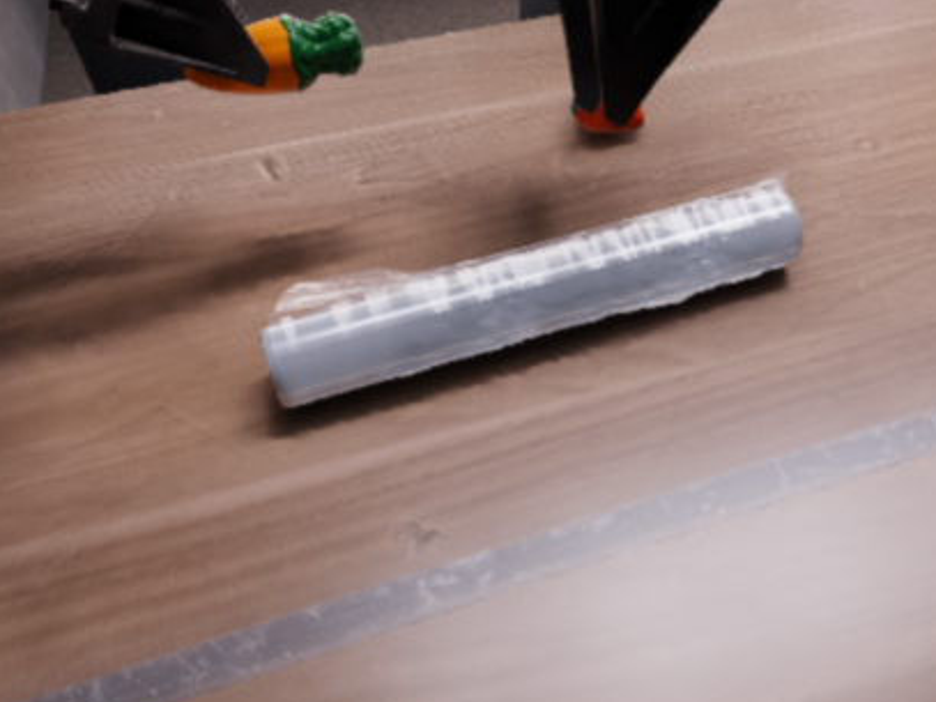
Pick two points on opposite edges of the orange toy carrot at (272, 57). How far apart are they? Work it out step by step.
Actual size ≈ 3.8 cm
Endpoints: (268, 18), (277, 94)
Size in pixels = √((277 − 268)² + (94 − 18)²) = 77 px
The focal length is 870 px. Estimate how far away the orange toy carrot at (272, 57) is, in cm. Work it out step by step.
Depth = focal length × actual size / size in pixels = 870 × 3.8 / 77 = 42.9 cm
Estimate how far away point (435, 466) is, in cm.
43.7
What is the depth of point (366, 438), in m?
0.449
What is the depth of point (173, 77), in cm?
89.3
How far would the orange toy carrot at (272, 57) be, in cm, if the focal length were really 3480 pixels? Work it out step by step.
Depth = focal length × actual size / size in pixels = 3480 × 3.8 / 77 = 171.7 cm
